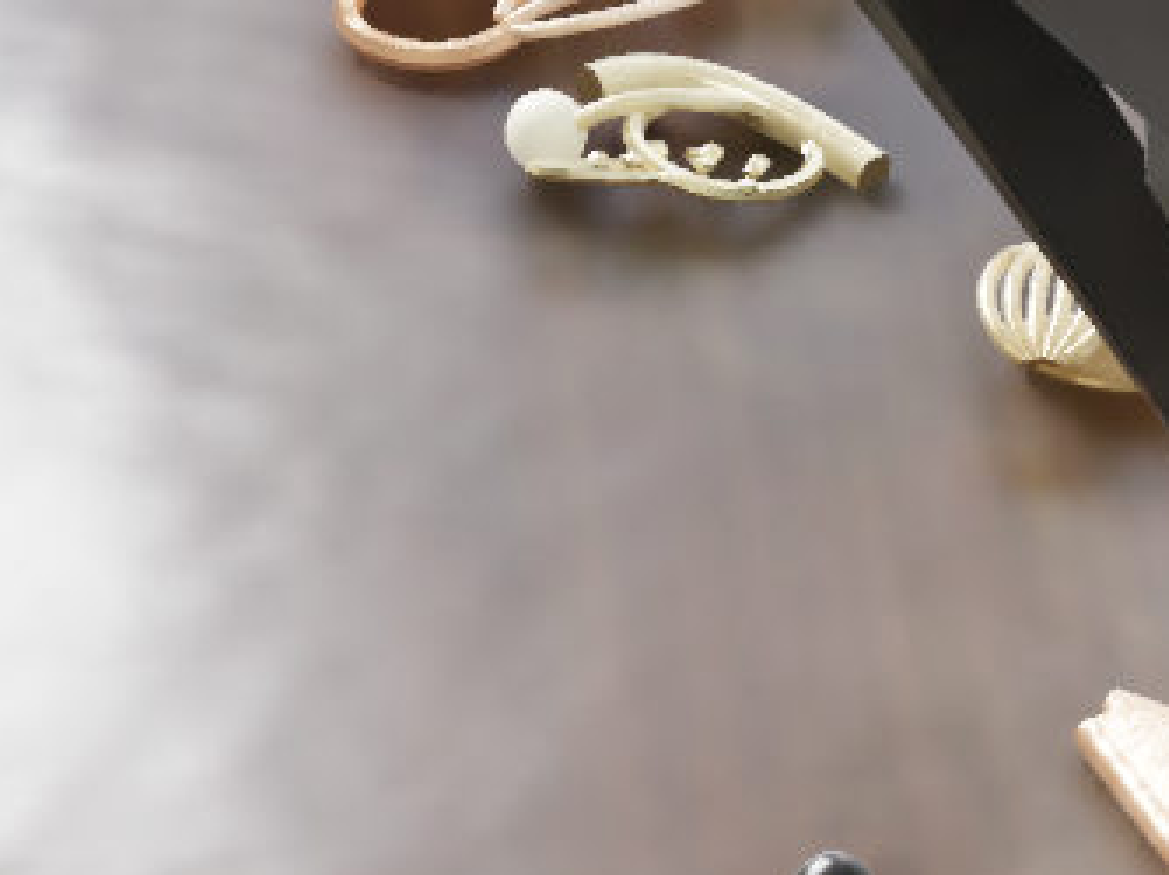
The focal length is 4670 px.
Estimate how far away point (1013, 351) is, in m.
0.41
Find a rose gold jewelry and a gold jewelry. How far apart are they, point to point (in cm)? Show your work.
Rose gold jewelry: pixel (498, 40), depth ~ 45.3 cm
Gold jewelry: pixel (638, 96), depth ~ 43.6 cm
Offset across the image ~ 1.7 cm
Depth offset = 45.3 - 43.6 = 1.7 cm
Distance = sqrt(offset across the image**2 + depth offset**2) = sqrt(1.7**2 + 1.7**2) = 2.4 cm
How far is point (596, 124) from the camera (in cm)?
43.6
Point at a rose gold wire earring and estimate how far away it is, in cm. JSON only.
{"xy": [537, 8], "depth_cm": 45.4}
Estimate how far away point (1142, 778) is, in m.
0.37
